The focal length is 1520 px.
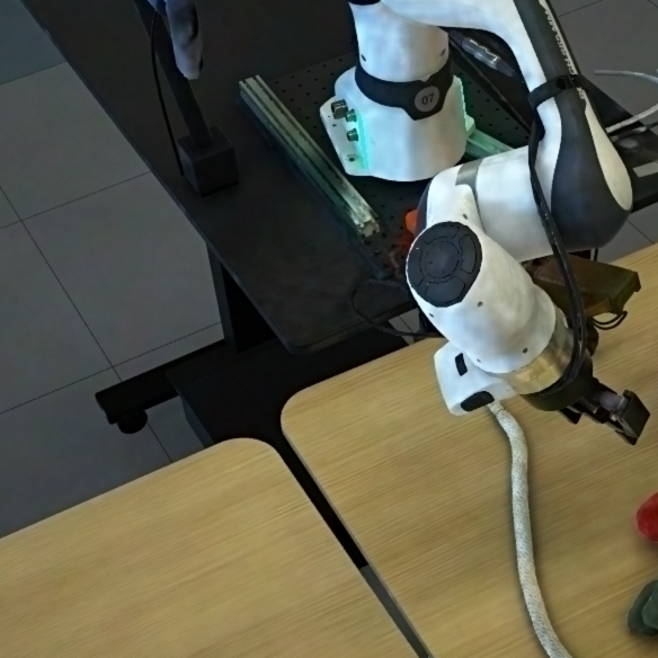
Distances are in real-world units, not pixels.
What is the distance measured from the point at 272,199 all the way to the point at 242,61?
0.34 metres

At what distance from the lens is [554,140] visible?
126.4cm

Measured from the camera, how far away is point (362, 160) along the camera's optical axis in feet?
6.40

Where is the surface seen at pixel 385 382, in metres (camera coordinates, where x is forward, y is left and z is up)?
(1.779, -0.066, -0.063)

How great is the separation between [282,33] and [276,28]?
1.6 cm

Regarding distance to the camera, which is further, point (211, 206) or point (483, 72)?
point (483, 72)

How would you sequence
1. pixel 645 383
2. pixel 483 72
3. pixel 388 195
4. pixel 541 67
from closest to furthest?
1. pixel 541 67
2. pixel 645 383
3. pixel 388 195
4. pixel 483 72

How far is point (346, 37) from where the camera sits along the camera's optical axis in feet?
7.44

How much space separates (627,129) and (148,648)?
0.97 metres

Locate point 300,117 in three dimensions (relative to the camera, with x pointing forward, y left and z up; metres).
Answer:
(2.109, 0.040, 0.292)

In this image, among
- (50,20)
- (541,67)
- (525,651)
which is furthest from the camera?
(50,20)

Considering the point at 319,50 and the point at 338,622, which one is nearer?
the point at 338,622

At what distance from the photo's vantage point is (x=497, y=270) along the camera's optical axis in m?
1.23

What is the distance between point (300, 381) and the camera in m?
2.96

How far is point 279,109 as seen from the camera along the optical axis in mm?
2096

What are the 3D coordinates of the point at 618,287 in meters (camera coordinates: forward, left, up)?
(1.344, -0.255, 0.036)

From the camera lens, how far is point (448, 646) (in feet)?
4.94

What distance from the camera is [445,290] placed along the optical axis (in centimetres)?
122.9

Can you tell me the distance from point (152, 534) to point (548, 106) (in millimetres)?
667

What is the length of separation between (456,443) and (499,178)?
0.49 metres

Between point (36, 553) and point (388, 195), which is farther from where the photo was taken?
point (388, 195)

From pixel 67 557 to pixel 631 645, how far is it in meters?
0.60

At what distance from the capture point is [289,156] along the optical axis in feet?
6.72
